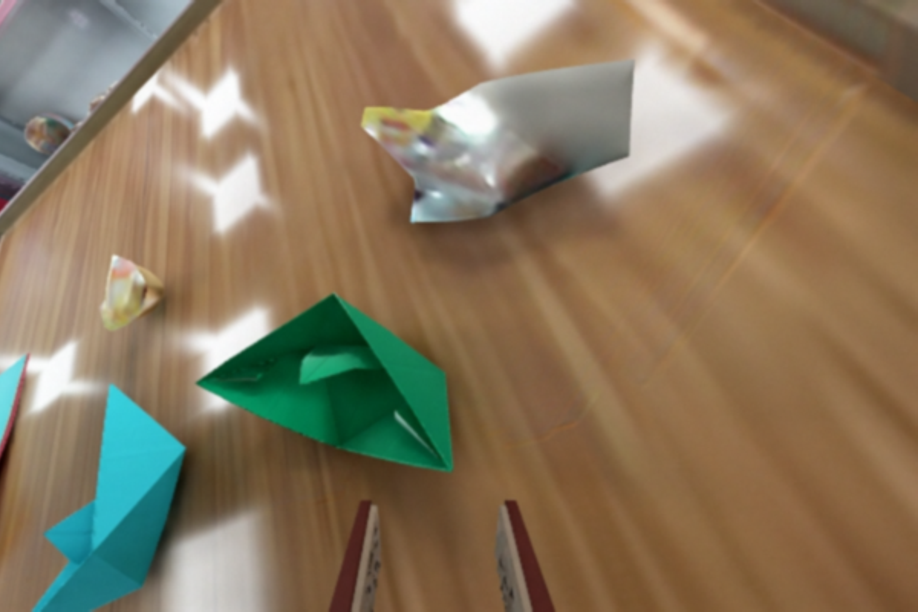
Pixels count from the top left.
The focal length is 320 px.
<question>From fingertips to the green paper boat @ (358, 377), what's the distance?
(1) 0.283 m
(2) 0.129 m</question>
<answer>2</answer>
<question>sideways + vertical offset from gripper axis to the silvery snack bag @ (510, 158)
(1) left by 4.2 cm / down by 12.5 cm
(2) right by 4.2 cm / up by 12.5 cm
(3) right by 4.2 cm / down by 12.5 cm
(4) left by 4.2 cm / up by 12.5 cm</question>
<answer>2</answer>
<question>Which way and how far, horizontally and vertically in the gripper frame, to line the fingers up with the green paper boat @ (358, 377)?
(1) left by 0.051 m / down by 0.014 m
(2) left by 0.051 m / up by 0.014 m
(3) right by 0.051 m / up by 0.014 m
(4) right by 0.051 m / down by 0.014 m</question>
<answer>1</answer>
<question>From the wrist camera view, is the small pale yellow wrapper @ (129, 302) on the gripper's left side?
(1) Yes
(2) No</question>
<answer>1</answer>
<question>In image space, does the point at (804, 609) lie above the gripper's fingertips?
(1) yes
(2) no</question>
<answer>2</answer>
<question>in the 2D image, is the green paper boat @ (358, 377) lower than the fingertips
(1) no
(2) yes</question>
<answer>1</answer>
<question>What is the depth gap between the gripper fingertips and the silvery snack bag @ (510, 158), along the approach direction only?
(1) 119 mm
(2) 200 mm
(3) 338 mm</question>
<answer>1</answer>
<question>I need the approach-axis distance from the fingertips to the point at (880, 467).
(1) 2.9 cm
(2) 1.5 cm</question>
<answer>2</answer>
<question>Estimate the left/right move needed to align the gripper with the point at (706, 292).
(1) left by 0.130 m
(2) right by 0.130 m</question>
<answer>2</answer>
